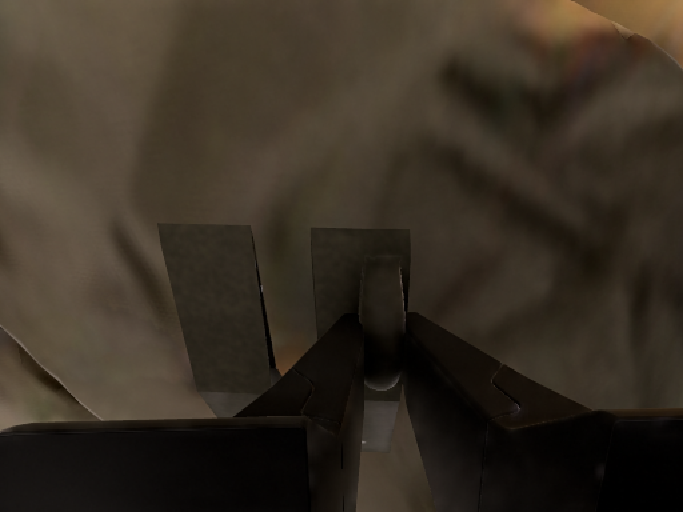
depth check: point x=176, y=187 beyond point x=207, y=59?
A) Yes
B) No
A) Yes
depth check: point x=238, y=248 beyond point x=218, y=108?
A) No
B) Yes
A) No
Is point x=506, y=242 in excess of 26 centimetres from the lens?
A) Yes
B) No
B) No
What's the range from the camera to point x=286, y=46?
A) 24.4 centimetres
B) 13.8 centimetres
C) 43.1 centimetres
B) 13.8 centimetres
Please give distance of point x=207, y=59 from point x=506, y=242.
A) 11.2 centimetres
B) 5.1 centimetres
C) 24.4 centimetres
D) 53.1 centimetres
A) 11.2 centimetres
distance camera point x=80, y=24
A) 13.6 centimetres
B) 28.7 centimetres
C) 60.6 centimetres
A) 13.6 centimetres
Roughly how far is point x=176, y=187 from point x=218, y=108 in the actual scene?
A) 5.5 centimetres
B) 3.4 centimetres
B) 3.4 centimetres
